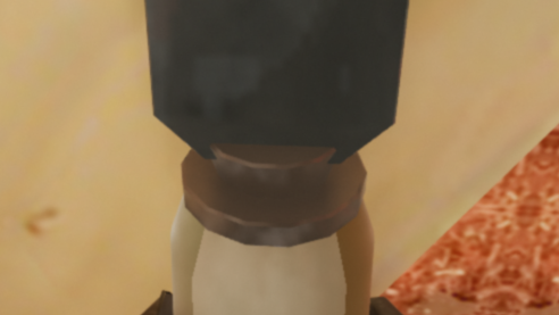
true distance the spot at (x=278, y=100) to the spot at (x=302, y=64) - 0.6 cm.
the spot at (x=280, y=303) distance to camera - 10.6 cm.
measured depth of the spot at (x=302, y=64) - 9.8 cm.
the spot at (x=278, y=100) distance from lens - 10.1 cm.
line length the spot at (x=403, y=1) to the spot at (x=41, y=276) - 9.6 cm.
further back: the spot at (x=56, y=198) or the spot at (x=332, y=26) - The spot at (x=56, y=198).
